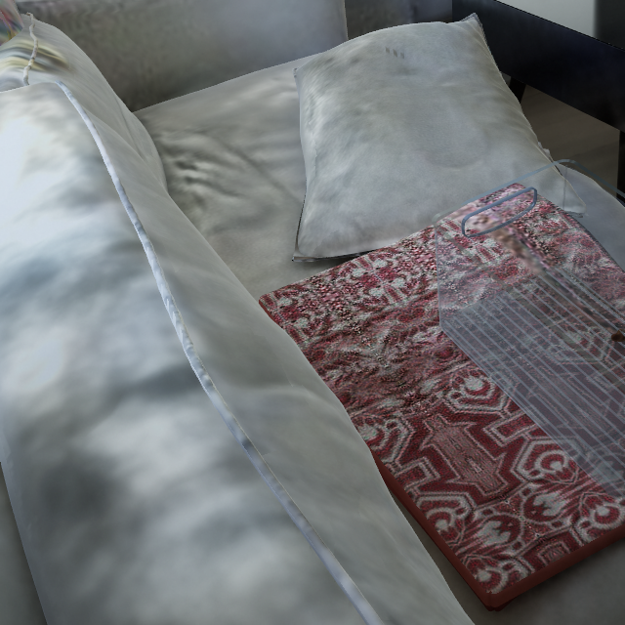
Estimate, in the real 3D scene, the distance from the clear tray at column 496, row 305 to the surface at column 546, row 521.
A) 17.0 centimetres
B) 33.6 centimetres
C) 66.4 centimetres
A)
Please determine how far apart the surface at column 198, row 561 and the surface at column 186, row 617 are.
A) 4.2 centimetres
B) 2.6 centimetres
B)
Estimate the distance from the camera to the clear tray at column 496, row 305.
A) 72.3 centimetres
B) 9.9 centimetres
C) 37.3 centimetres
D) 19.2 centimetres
A)
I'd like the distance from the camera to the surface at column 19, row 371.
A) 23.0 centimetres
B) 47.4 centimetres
B)
